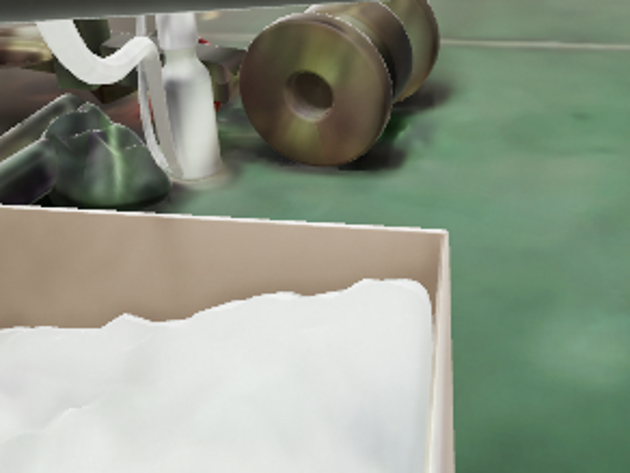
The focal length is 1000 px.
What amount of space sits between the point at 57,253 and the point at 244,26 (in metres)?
0.986

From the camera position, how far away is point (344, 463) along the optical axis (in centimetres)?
37.4

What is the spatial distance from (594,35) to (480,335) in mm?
680

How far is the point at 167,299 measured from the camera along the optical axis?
1.696 feet

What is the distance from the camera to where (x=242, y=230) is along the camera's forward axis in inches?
19.47

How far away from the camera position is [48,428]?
407 millimetres

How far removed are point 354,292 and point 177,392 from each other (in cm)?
10.6

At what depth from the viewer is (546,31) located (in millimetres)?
1324

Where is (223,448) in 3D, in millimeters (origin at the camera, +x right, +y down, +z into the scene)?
(-34, 77, 377)

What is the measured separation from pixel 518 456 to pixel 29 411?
336mm

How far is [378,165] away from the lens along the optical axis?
3.328 ft

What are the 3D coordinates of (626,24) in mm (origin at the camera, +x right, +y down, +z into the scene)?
(416, -283, 1322)

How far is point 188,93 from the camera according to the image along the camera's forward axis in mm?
966

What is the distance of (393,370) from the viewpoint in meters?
0.429

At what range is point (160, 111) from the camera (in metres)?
0.519

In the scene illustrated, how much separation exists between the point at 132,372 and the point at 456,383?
32.8cm

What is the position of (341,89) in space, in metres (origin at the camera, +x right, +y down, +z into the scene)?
(0.026, -0.143, 0.961)
